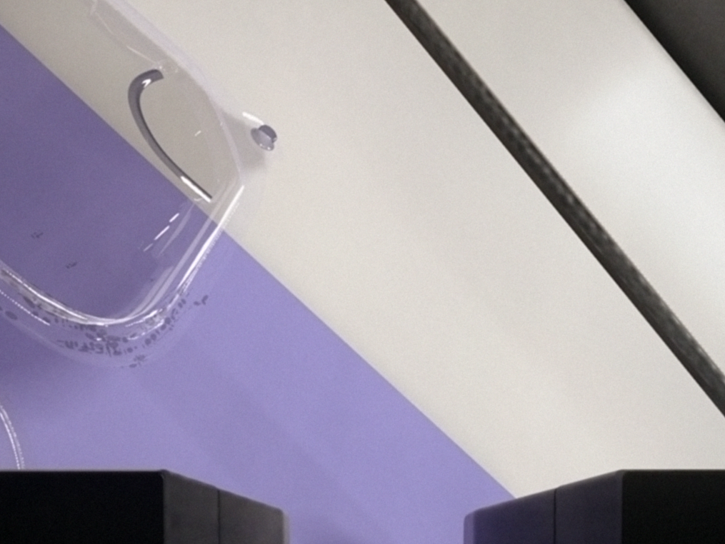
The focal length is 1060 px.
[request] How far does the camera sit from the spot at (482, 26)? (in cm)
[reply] 48.1 cm
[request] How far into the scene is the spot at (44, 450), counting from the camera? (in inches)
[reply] 10.8 in
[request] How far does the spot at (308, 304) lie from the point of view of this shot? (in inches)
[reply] 13.7 in
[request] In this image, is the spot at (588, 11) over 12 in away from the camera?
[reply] yes
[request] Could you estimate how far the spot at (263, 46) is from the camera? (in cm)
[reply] 39.3 cm
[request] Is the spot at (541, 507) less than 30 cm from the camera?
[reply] yes
